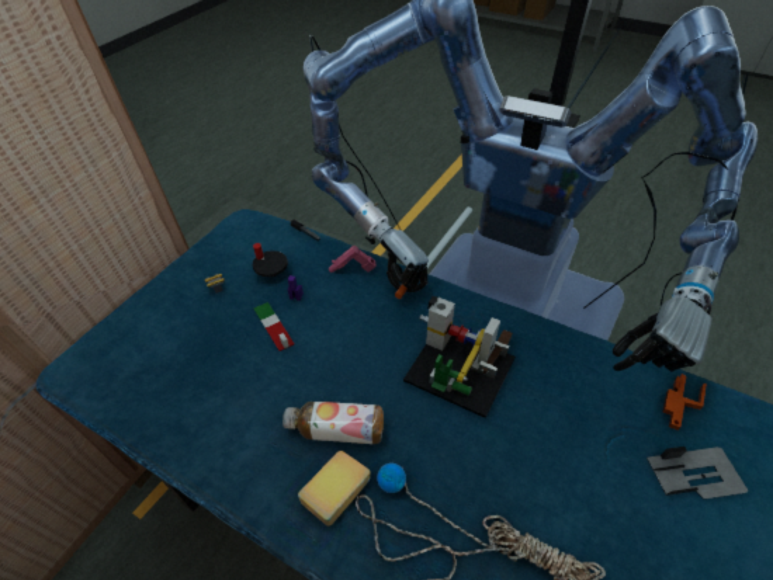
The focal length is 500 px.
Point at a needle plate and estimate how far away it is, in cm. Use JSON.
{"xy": [671, 479], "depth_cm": 85.8}
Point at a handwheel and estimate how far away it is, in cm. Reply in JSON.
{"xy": [276, 259], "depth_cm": 119.9}
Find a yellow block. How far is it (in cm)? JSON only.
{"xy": [325, 493], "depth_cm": 83.1}
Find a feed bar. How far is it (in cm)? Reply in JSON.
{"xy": [675, 405], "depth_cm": 93.9}
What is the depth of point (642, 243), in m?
2.28
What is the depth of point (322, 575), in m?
0.78
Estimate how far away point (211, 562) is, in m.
1.47
